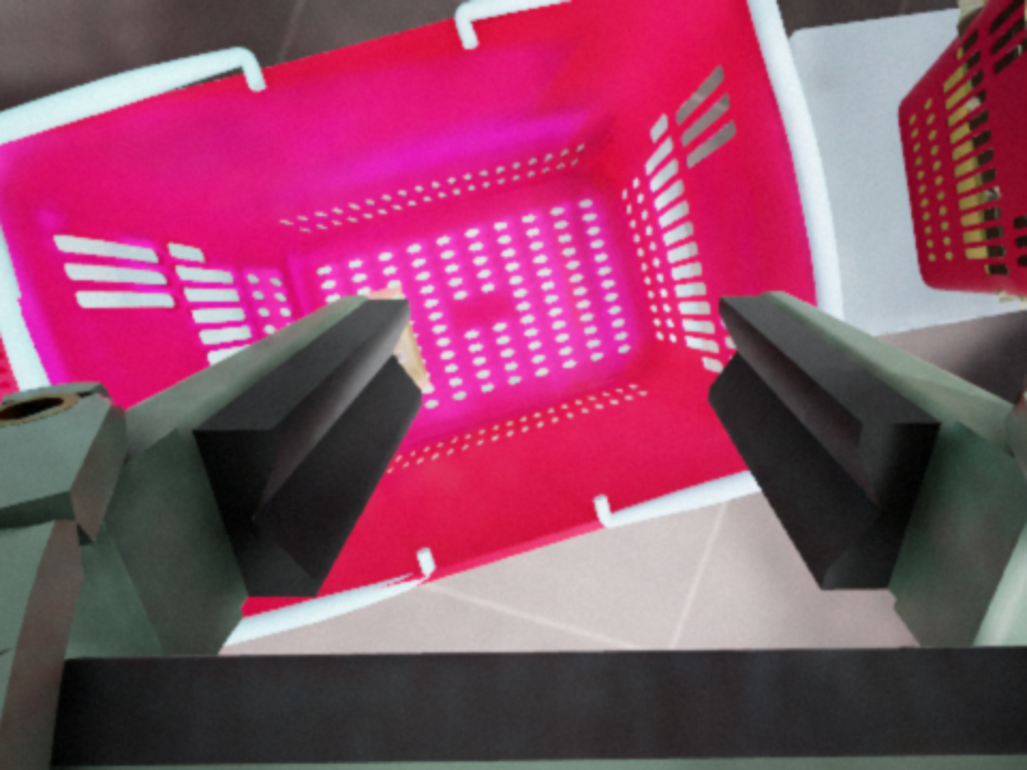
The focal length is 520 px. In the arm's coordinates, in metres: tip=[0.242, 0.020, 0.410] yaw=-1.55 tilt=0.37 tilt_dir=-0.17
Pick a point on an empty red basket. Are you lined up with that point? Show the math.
Empty red basket: pixel (120, 133)
Where the gripper would land: (534, 352)
Offset right in the picture: about -0.187 m
Offset up in the picture: about 0.099 m
Picture right, in the arm's axes = (cos(yaw), sin(yaw)) = (cos(-1.55), sin(-1.55)) = (0.021, -1.000)
Picture up, in the arm's axes = (-sin(yaw), cos(yaw)) = (1.000, 0.021)
Move = offset right * picture right + offset up * picture up = -0.187 * (0.021, -1.000) + 0.099 * (1.000, 0.021) = (0.095, 0.189) m
Goal = tip + move = (0.242, 0.020) + (0.095, 0.189) = (0.337, 0.209) m
Length of the move = sqrt(0.095^2 + 0.189^2) = 0.212 m
Lined up (within 0.02 m)? 0.212 >= 0.02, so no
